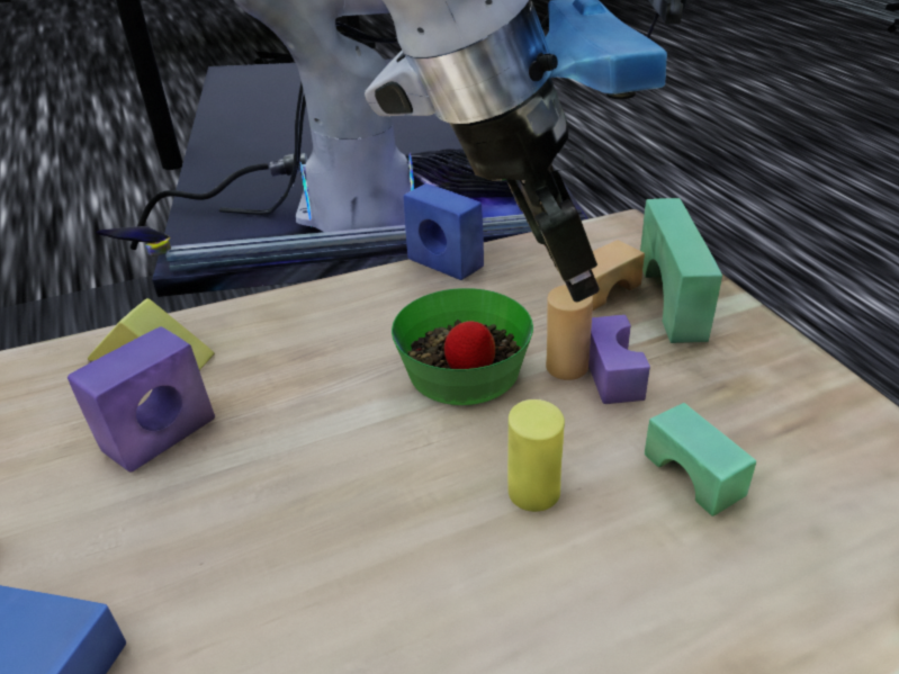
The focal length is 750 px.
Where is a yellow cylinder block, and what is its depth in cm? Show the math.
Pixel: (532, 475)
Edge pixels: (533, 511), (537, 399)
Apparent size = √((537 - 533)² + (511 - 399)²) = 112 px
Physical size ≈ 8.3 cm
Distance = focal length · physical size / apparent size = 750 · 8.3 / 112 = 55.6 cm
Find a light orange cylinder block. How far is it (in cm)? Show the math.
Pixel: (576, 325)
Edge pixels: (547, 332), (590, 332)
Apparent size = 590 - 547 = 43 px
Physical size ≈ 3.7 cm
Distance = focal length · physical size / apparent size = 750 · 3.7 / 43 = 64.5 cm
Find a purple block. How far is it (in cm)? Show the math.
Pixel: (122, 377)
Edge pixels: (120, 347), (170, 447)
Apparent size = √((170 - 120)² + (447 - 347)²) = 112 px
Physical size ≈ 8.6 cm
Distance = focal length · physical size / apparent size = 750 · 8.6 / 112 = 57.6 cm
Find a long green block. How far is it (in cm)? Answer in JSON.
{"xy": [662, 246], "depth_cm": 72.3}
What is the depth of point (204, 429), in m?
0.596
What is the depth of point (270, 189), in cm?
117.8
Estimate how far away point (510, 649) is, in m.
0.452
